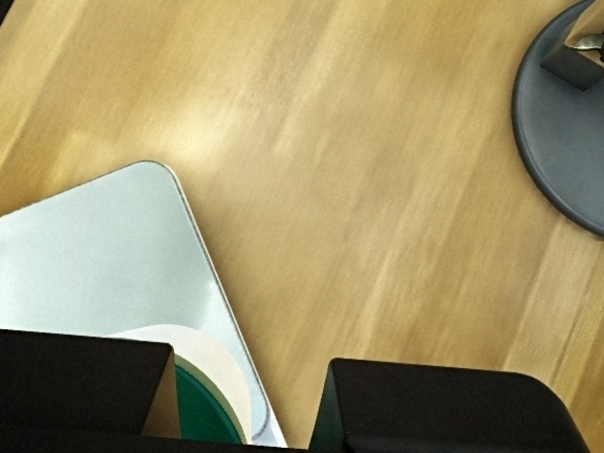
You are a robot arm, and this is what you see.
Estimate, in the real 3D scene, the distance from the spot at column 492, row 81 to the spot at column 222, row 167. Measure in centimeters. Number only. 16.3
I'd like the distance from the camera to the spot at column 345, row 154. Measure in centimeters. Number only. 34.1
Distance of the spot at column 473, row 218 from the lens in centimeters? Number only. 34.1
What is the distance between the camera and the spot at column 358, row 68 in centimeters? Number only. 34.9
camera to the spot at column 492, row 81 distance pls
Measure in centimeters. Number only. 35.3
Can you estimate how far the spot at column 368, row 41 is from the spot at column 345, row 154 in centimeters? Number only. 6.9
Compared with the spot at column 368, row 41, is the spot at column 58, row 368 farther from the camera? No.
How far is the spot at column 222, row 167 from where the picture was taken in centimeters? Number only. 33.5
